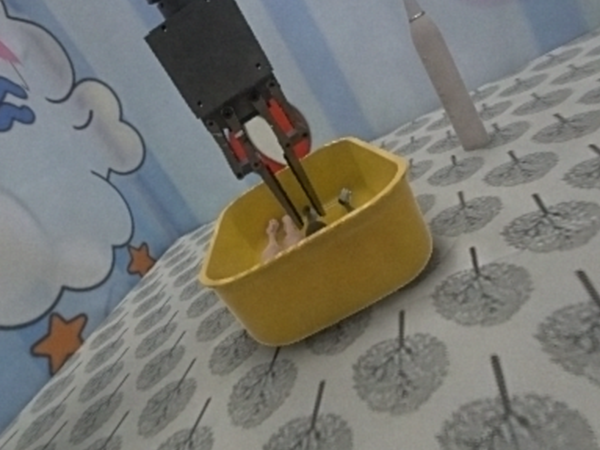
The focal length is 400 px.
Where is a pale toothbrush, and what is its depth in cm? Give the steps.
Location: (472, 140)
Endpoints: (416, 16), (478, 148)
Apparent size = sqrt((478 - 416)^2 + (148 - 16)^2) = 146 px
Actual size ≈ 13.5 cm
Depth = focal length * actual size / apparent size = 400 * 13.5 / 146 = 37.0 cm
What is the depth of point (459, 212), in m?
0.299
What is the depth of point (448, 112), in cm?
37.9
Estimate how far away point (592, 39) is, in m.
0.473
